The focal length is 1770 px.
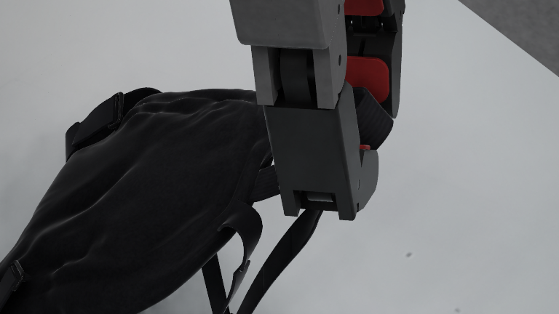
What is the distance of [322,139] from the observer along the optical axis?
934mm

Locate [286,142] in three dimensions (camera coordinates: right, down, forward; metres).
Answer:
(0.004, -0.008, 0.942)

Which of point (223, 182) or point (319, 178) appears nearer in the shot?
point (319, 178)

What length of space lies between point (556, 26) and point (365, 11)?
156.4 cm

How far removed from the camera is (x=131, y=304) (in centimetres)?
109.3

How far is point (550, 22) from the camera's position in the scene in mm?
2563

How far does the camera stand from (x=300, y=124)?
3.047 feet

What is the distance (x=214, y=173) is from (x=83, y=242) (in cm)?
9.9

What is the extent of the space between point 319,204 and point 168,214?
13.8 centimetres

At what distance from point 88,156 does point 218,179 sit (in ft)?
0.522

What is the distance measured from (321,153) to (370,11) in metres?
0.132

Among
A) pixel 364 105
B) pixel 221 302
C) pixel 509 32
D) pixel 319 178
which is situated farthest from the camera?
pixel 509 32

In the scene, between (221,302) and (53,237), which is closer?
(53,237)

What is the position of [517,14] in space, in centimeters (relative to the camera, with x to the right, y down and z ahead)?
(34.5, -20.6, 256.3)

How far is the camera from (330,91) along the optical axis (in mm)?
904

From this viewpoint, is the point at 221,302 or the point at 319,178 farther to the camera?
the point at 221,302

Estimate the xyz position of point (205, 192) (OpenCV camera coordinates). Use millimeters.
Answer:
(-46, 22, 1104)

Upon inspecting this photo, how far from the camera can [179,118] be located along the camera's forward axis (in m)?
1.189

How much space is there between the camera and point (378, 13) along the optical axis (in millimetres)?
1039

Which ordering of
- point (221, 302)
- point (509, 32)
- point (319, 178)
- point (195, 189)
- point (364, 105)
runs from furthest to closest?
point (509, 32)
point (221, 302)
point (195, 189)
point (364, 105)
point (319, 178)

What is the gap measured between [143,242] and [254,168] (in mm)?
83

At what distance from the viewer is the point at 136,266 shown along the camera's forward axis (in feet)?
3.582

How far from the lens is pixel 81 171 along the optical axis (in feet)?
3.987
